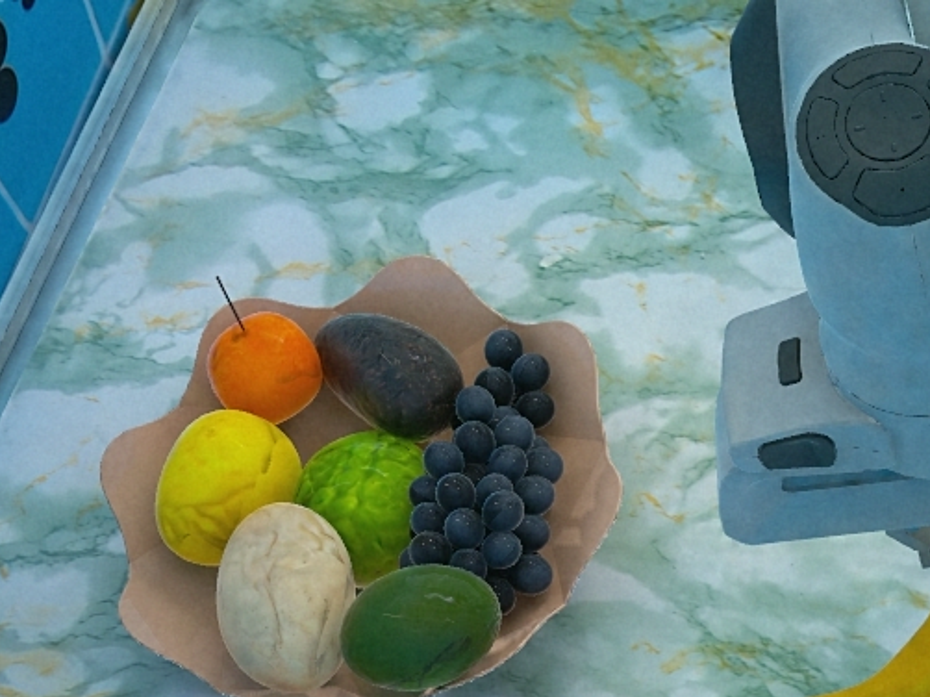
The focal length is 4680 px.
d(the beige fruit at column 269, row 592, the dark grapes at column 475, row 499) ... 0.1 m.
